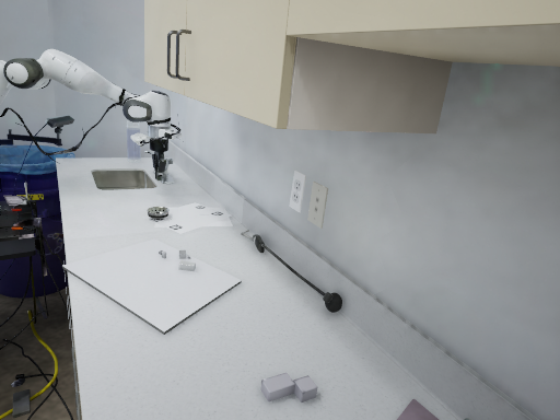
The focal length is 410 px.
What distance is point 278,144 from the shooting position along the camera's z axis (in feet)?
4.327

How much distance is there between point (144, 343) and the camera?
0.865 m

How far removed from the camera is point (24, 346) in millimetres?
2050

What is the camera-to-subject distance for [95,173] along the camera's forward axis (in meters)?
2.125

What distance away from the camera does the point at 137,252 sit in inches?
49.12

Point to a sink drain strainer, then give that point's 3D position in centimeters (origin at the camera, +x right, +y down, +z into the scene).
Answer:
(160, 212), at (-46.6, 1.1, 157.8)

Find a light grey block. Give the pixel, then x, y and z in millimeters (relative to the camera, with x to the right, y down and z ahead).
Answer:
[283,380], at (7, 324, 773)

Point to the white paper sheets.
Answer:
(202,217)

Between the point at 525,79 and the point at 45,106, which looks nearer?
the point at 525,79

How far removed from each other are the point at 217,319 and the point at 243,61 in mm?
595

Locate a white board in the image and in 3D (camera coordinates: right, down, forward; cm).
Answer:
[154, 290], at (-32.5, 20.9, 105.3)

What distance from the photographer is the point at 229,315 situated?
0.996 m

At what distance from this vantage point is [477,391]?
72.0cm

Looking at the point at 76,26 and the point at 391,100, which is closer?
the point at 391,100

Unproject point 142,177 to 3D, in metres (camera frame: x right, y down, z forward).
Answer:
(-0.758, -0.178, 2.238)

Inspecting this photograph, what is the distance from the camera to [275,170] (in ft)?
4.430

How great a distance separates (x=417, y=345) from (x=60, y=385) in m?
1.701

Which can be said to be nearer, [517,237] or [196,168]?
[517,237]

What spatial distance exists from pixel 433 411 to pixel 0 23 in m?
2.940

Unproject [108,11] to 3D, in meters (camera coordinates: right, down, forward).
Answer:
(-1.003, -1.163, 2.375)

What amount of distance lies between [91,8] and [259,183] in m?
1.784
